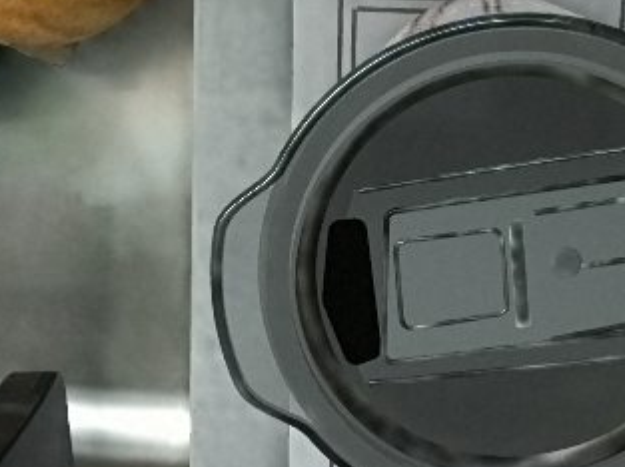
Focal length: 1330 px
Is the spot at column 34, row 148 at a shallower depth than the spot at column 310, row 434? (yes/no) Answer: no
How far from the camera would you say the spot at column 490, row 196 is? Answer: The depth of the spot at column 490, row 196 is 21.9 centimeters.
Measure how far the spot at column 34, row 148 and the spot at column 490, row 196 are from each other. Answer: Measured point to point, the spot at column 34, row 148 and the spot at column 490, row 196 are 34.6 centimeters apart.
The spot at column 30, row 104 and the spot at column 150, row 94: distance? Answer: The distance of the spot at column 30, row 104 from the spot at column 150, row 94 is about 4.8 centimeters.
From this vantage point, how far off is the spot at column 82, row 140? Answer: The estimated depth of the spot at column 82, row 140 from the camera is 53.1 centimeters.
